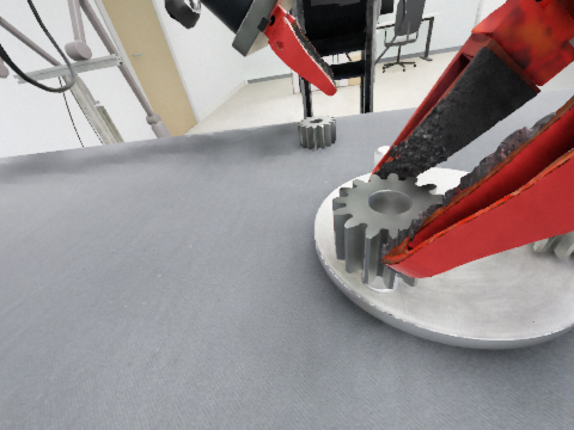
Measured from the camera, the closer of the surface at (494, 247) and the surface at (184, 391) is the surface at (494, 247).
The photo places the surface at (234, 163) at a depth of 11 inches.
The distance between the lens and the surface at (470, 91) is 3 inches.
